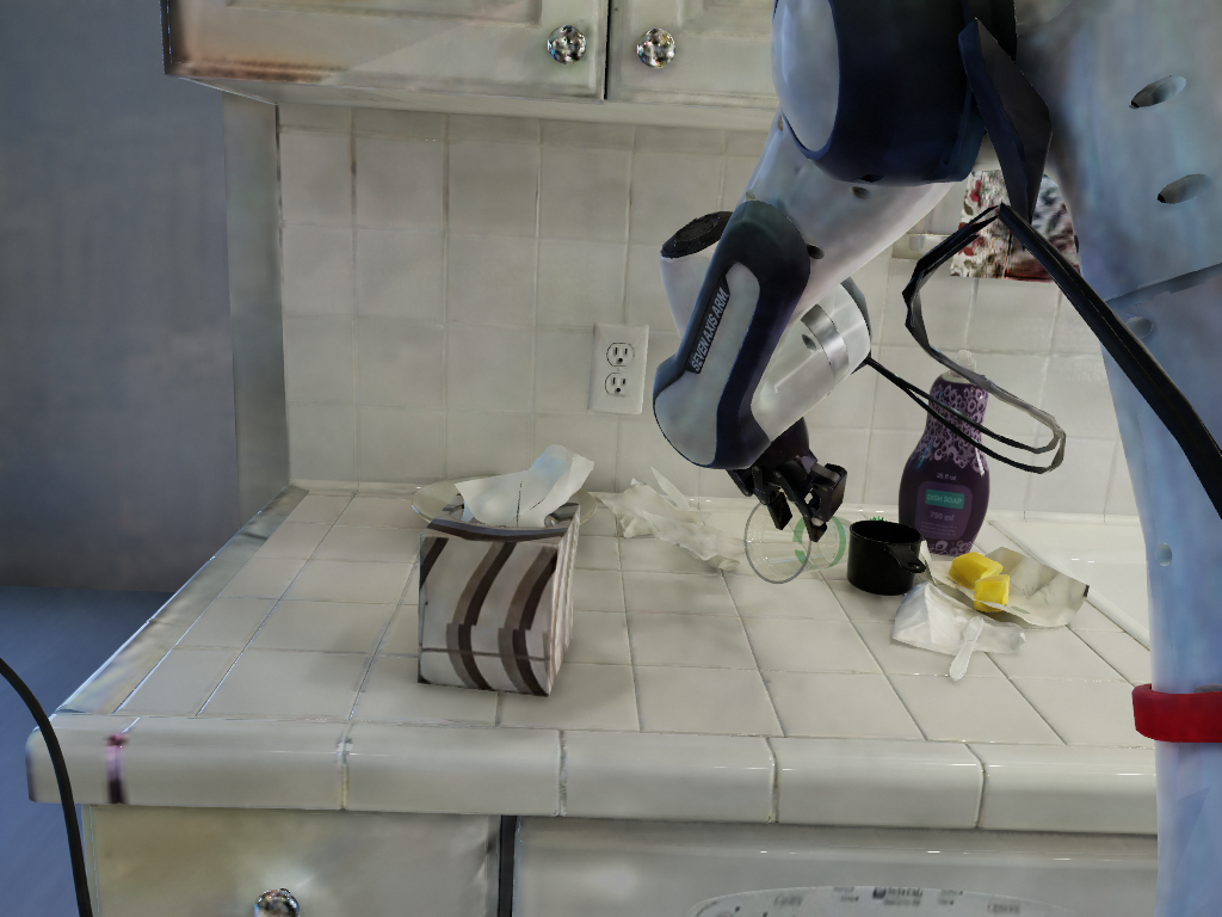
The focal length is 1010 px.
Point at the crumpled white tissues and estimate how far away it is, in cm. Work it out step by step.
Position in the image: (699, 539)
Edges: (643, 516), (732, 555)
Apparent size = √((732 - 643)² + (555 - 516)²) = 97 px
Actual size ≈ 11.2 cm
Depth = focal length × actual size / apparent size = 1010 × 11.2 / 97 = 116.6 cm
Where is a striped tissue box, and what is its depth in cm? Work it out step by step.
Position in the image: (491, 599)
Edges: (488, 691), (499, 525)
Apparent size = √((499 - 488)² + (691 - 525)²) = 166 px
Actual size ≈ 13.7 cm
Depth = focal length × actual size / apparent size = 1010 × 13.7 / 166 = 83.4 cm
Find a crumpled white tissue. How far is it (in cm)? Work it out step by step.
Position in the image: (915, 622)
Edges: (910, 590), (1023, 632)
Apparent size = √((1023 - 910)² + (632 - 590)²) = 121 px
Actual size ≈ 12.0 cm
Depth = focal length × actual size / apparent size = 1010 × 12.0 / 121 = 100.2 cm
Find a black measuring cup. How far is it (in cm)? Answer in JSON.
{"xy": [872, 570], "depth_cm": 105.7}
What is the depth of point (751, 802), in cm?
73.9
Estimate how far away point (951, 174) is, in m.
0.35
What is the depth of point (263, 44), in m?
0.89
